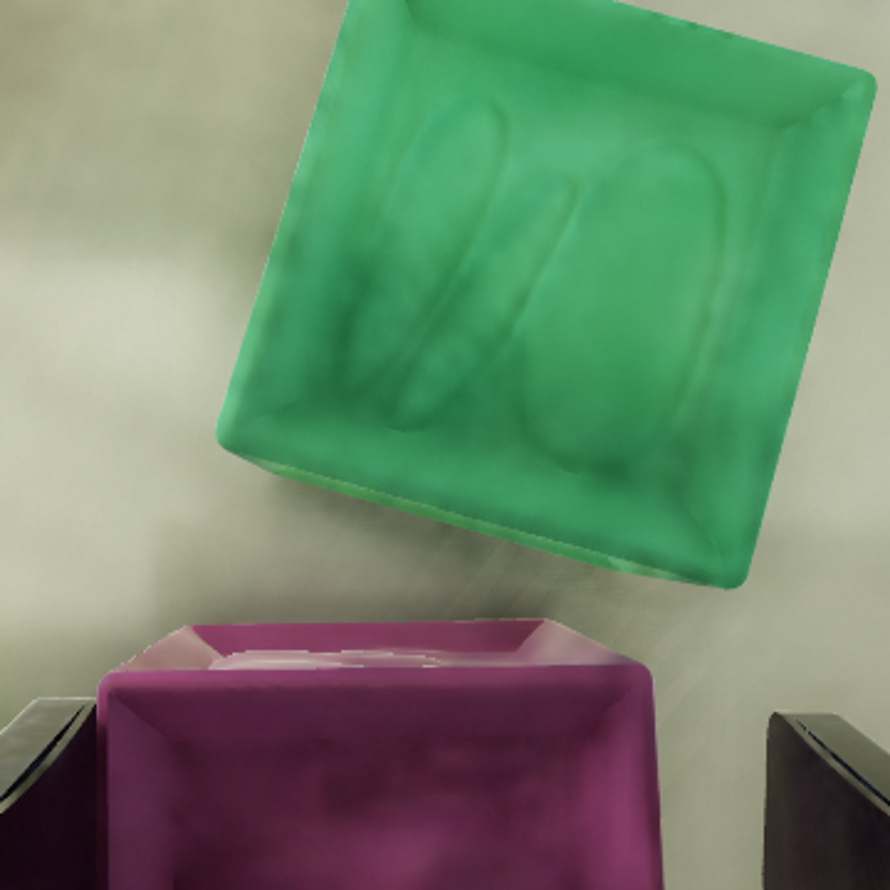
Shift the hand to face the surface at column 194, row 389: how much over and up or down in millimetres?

left: 34, then up: 42

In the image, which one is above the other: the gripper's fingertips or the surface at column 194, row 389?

The surface at column 194, row 389

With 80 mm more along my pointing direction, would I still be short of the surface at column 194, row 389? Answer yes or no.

No

